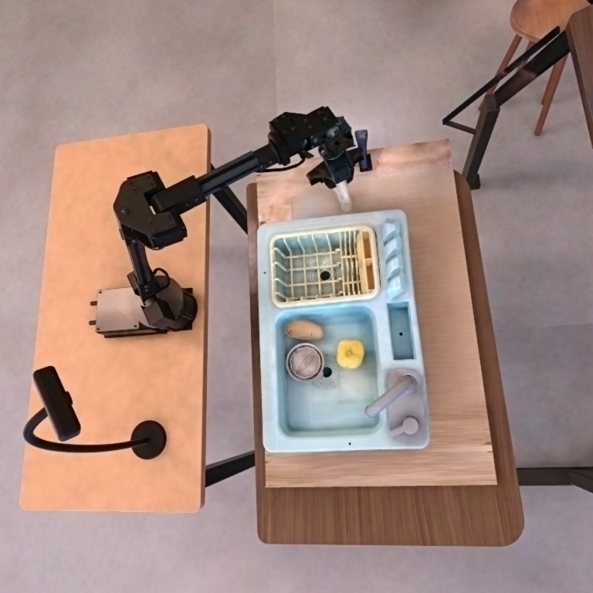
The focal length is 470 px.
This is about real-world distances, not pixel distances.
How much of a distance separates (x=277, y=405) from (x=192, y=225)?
435 mm

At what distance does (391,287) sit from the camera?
762mm

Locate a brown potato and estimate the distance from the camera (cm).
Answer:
(301, 330), 81.1 cm

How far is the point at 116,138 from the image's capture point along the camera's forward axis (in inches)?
42.33

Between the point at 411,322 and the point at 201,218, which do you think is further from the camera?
the point at 201,218

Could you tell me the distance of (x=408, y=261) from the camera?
77.8 cm

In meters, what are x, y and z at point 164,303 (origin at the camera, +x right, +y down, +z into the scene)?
(-0.238, 0.013, 0.844)

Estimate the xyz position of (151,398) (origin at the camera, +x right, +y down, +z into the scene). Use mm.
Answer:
(-283, 200, 918)

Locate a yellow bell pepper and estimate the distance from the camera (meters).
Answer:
[353,352], 0.756 meters

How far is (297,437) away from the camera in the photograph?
75.3 cm

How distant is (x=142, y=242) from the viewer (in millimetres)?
607

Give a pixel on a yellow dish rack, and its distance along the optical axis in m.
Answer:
(369, 279), 0.820 m

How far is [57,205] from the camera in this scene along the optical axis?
1.07 meters

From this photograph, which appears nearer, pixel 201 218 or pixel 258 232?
pixel 258 232

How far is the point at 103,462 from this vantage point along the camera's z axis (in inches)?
35.79

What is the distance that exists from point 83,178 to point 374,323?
74.8cm

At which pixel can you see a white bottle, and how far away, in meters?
(344,195), 0.817 meters

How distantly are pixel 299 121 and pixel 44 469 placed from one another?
0.82 metres

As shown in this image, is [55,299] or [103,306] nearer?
[103,306]

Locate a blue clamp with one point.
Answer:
(364, 133)

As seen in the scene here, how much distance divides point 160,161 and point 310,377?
0.59 meters

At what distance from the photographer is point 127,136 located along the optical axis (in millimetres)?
1071
